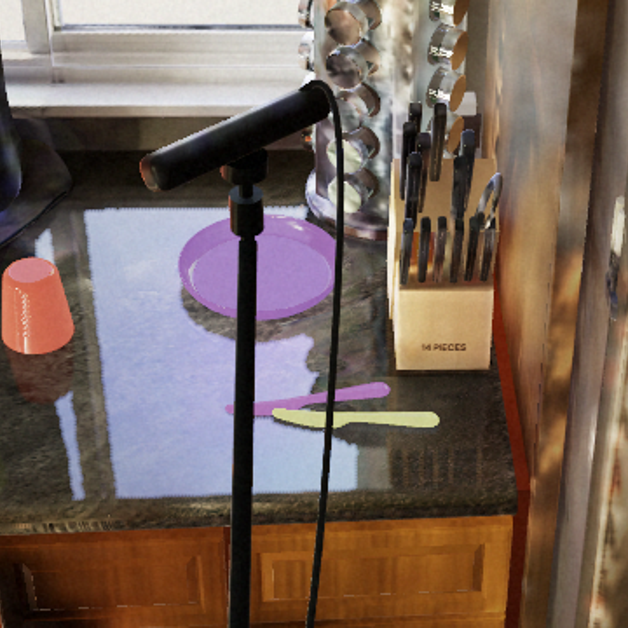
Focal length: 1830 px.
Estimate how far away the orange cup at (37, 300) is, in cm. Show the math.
Real size ≈ 10.4 cm
Endpoints: (37, 258), (37, 354)
Size in the image = 354 - 258 = 96 px
Depth = focal length × real size / size in the image = 1830 × 10.4 / 96 = 198.2 cm
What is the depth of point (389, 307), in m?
2.054
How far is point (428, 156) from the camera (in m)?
1.801
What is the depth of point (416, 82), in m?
2.058
